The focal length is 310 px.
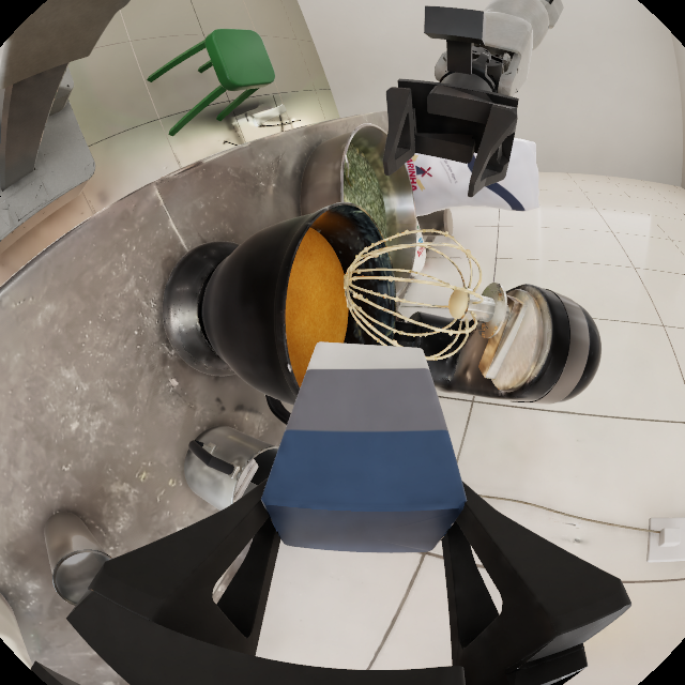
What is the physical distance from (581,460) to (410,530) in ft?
1.82

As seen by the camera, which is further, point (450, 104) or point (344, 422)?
point (450, 104)

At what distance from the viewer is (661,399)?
1.345 ft

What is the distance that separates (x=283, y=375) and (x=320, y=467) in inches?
6.77

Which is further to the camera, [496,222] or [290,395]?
[496,222]

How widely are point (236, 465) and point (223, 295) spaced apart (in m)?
0.20

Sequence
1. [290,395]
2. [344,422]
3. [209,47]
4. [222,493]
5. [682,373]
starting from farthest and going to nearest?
[209,47] > [682,373] > [222,493] > [290,395] > [344,422]

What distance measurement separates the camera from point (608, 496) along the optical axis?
13.75 inches

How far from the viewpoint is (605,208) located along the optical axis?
110.3cm

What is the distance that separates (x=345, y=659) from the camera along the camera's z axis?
0.976ft

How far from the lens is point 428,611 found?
333 millimetres

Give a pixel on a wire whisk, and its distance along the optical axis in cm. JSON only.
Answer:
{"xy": [491, 318], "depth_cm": 27.9}

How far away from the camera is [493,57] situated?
0.21 metres

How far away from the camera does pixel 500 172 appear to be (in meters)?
0.20

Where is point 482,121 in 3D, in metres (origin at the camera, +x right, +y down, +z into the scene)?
(0.108, -0.171, 0.182)

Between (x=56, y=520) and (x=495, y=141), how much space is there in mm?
537

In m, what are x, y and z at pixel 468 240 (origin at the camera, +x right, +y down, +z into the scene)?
(0.521, -0.423, 1.173)

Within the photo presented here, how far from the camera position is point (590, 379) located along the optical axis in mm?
254
